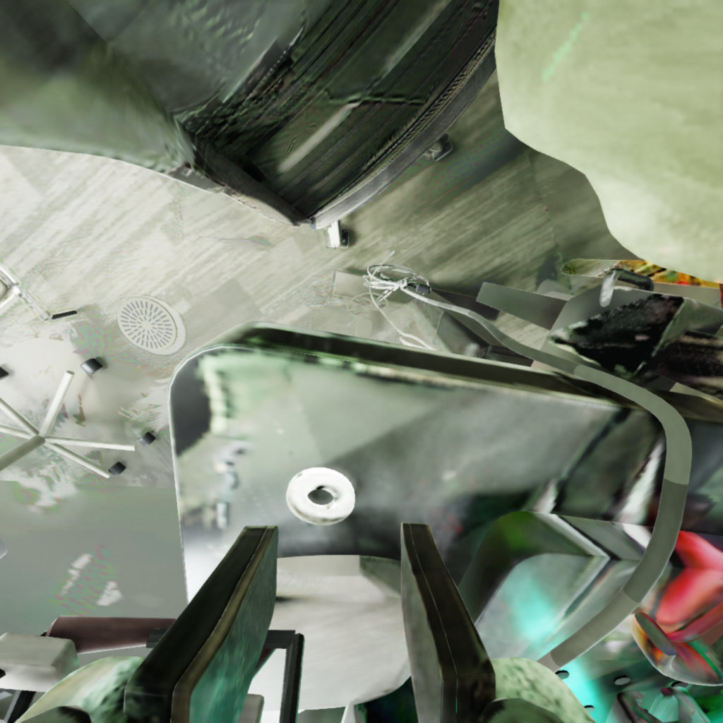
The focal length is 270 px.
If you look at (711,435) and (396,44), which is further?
(396,44)

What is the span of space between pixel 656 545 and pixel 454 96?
0.56 metres

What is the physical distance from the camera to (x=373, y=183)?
451 millimetres

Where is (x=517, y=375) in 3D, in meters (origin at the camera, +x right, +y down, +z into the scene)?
(0.046, 0.004, 0.080)

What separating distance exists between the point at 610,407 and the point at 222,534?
0.12 metres

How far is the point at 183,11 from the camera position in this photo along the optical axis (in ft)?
0.25

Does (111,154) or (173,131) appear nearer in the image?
(111,154)

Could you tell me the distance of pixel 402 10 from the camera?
23.3 cm

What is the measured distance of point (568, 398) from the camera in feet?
0.23

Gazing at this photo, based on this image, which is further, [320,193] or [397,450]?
[320,193]

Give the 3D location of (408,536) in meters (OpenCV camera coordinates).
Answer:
(0.011, 0.041, 0.063)

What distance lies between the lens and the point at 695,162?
0.094 feet

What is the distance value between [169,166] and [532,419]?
162mm

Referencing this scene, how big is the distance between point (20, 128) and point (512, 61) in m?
0.08

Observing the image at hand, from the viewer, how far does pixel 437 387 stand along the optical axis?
0.07 metres

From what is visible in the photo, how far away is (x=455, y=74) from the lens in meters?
0.38

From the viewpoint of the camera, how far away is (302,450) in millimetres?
76
